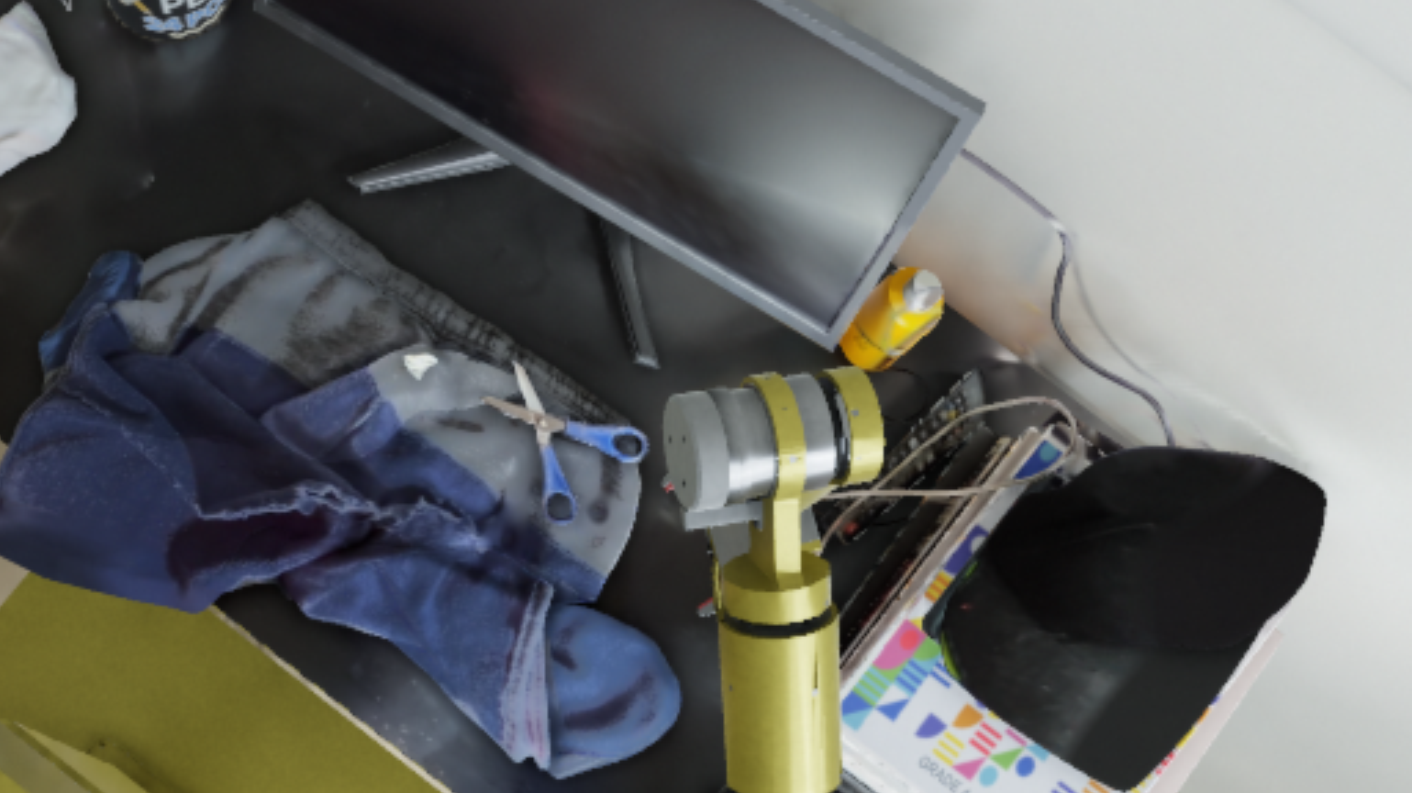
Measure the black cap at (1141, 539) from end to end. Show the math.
Real size ≈ 21.3 cm
Edge pixels: (1010, 511), (1306, 575)
Apparent size = √((1306 − 1010)² + (575 − 511)²) = 303 px
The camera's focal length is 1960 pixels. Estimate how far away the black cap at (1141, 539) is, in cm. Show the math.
Distance = focal length × real size ÷ apparent size = 1960 × 21.3 ÷ 303 = 137.8 cm
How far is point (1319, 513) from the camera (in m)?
1.40
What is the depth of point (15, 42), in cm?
153.5
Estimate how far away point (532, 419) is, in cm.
150.7
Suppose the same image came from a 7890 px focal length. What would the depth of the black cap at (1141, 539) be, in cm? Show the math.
Distance = focal length × real size ÷ apparent size = 7890 × 21.3 ÷ 303 = 554.6 cm
